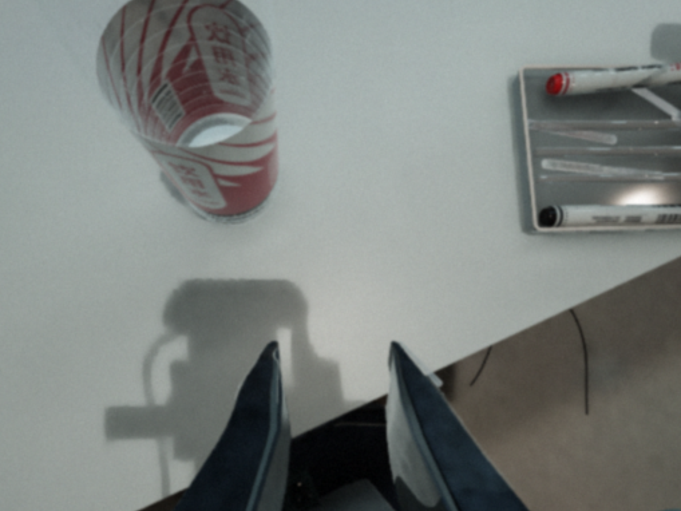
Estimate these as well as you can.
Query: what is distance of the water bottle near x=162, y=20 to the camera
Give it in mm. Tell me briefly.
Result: Depth: 86mm.
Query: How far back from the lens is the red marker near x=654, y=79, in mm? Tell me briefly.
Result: Around 296mm.
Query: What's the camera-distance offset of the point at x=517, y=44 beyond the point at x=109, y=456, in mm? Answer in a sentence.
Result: The gap is 88mm.
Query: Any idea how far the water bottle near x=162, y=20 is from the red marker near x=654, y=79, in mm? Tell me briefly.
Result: Just about 342mm.
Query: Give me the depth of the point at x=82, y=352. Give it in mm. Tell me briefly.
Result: 233mm or so.
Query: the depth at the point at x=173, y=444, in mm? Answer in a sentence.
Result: The point at x=173, y=444 sits about 232mm away.
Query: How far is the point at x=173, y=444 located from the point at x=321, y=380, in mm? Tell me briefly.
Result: Estimated: 103mm.
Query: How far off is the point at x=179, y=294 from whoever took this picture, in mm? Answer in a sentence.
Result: I'd estimate 247mm.
